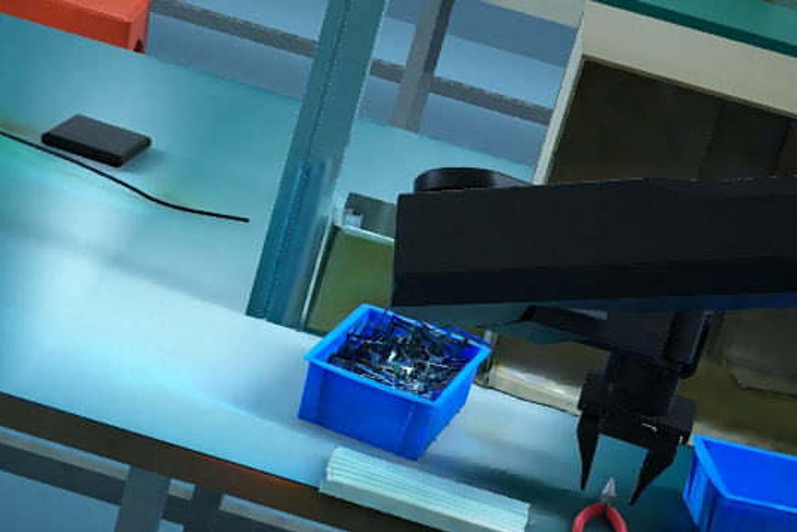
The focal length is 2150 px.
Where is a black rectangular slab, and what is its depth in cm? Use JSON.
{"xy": [95, 134], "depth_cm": 259.5}
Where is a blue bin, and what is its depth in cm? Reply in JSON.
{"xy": [338, 399], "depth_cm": 195.7}
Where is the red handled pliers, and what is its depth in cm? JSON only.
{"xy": [594, 510], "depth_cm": 193.3}
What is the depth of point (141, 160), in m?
2.60
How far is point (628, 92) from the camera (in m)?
2.32
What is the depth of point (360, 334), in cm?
206.6
